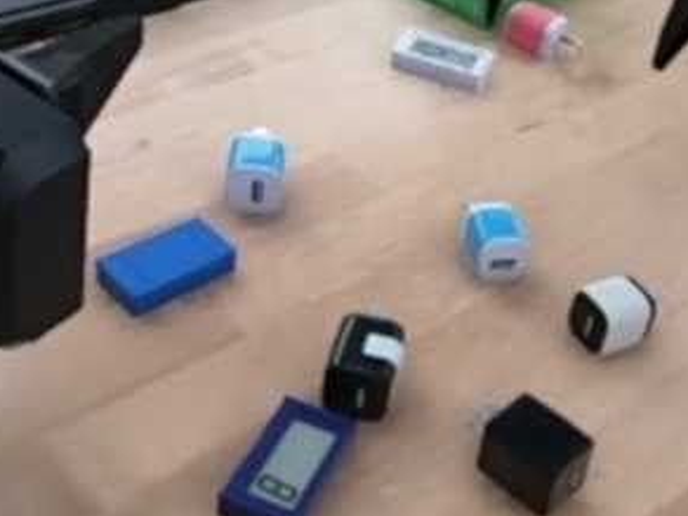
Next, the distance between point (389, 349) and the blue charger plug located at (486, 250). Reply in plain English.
Roughly 4 inches.

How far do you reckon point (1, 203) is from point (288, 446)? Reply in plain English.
About 10 inches apart.

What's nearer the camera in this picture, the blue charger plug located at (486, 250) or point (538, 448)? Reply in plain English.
Closer: point (538, 448)

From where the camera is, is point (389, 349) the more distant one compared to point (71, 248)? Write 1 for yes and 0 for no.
1

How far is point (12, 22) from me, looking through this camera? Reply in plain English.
Around 27 inches.

